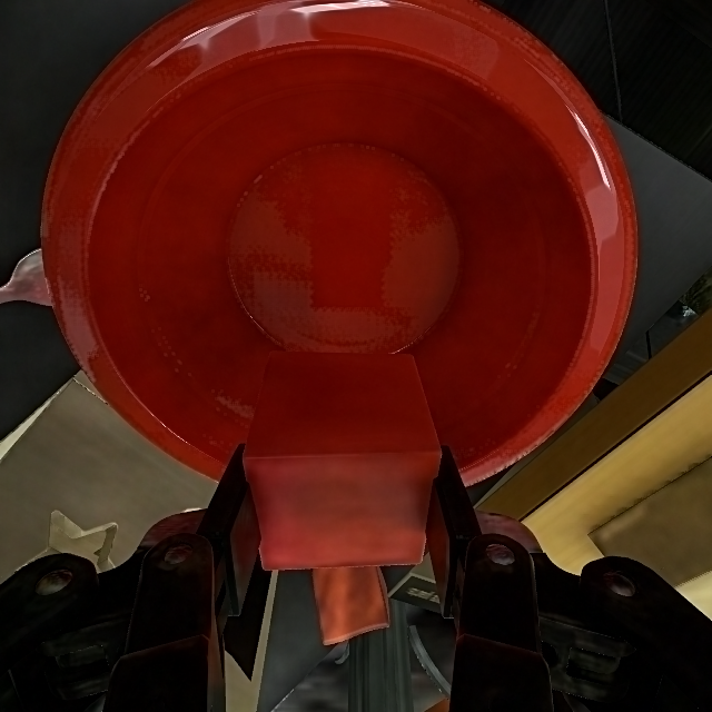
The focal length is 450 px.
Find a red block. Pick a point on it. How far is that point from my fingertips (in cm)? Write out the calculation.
Where the fingertips would meet: at (345, 470), depth ≈ 12.9 cm
Red block: at (316, 446), depth ≈ 10.4 cm
Forward = object depth − fingertip depth = 10.4 − 12.9 = -2.5 cm
Right of the fingertips ≈ -0.6 cm
Down from the fingertips ≈ -1.2 cm
Straight-line distance = √(forward² + right² + down²) = √((-2.5)² + (-0.6)² + (-1.2)²) = 2.8 cm
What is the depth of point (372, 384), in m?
0.127
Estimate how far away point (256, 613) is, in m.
0.222
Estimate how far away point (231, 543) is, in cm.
9.1
